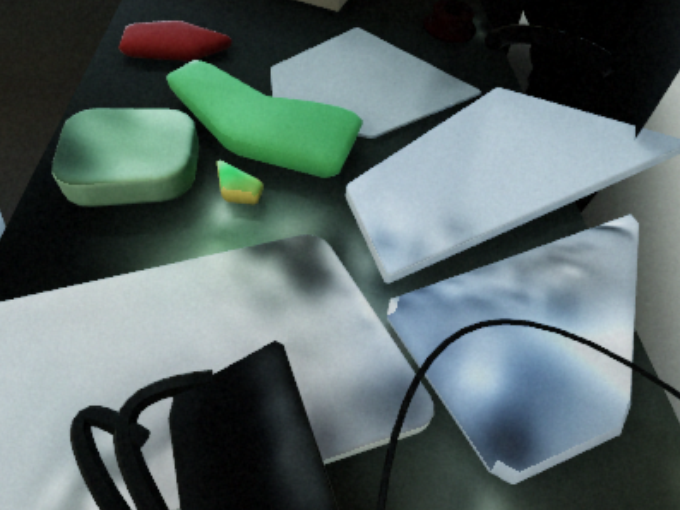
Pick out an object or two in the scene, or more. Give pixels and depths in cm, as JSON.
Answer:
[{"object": "pale green block", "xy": [149, 171], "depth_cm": 18.4}, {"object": "flat angular slab", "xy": [507, 416], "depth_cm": 14.6}, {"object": "green toy", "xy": [322, 151], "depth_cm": 19.5}, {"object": "small red toy", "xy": [173, 47], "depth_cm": 23.7}]

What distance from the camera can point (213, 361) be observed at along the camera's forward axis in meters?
0.157

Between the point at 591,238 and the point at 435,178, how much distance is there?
0.065 meters

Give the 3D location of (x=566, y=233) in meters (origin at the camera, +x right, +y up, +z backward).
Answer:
(0.098, 0.011, -0.201)

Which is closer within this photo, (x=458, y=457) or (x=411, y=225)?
(x=458, y=457)

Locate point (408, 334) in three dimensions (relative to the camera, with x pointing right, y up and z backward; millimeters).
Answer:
(23, -24, -161)

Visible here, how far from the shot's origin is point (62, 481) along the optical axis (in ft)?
0.461

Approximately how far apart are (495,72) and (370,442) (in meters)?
0.210

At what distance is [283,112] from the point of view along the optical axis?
19.9 cm

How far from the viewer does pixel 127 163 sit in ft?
0.609

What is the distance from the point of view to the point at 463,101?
0.243m

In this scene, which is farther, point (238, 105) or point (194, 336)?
point (238, 105)

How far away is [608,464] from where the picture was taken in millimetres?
156

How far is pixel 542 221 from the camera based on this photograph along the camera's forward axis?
20.3 centimetres

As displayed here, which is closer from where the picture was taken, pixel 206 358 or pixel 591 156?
pixel 206 358

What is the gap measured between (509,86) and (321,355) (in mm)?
187

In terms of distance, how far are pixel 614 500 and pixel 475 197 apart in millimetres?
108

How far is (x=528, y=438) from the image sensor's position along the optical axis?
0.471 ft
